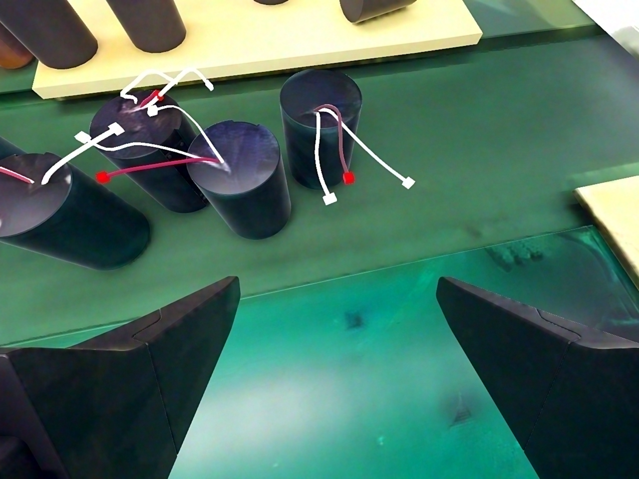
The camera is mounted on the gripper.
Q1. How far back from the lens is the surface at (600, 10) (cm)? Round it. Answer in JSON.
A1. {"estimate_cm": 39}

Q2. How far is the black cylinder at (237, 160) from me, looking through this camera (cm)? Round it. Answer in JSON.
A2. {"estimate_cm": 20}

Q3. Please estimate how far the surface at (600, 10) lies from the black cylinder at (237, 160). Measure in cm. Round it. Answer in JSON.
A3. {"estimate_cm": 62}

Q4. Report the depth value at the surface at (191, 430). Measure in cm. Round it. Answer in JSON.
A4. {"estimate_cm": 20}

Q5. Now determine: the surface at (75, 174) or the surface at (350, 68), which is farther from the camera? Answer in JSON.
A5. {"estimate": "surface at (350, 68)"}

